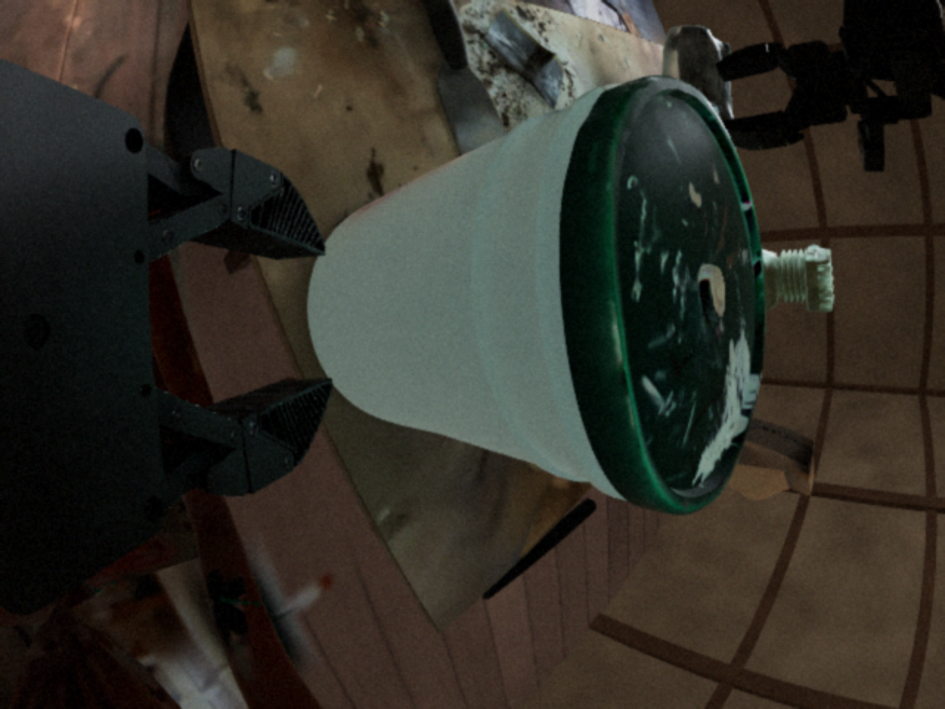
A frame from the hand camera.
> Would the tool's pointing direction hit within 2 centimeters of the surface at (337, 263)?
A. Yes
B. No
B
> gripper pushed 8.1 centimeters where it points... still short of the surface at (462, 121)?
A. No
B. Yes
B
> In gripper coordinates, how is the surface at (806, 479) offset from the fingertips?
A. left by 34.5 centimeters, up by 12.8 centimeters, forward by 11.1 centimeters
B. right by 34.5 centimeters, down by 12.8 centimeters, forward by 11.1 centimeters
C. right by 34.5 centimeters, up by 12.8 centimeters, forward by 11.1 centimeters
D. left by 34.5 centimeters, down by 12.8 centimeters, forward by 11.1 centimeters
B
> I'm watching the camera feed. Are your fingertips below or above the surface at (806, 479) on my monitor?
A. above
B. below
A
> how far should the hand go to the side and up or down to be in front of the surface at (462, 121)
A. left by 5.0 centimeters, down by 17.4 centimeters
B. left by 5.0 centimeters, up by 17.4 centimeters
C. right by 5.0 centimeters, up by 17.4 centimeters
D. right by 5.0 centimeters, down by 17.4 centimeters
C
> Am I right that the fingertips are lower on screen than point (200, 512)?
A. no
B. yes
A
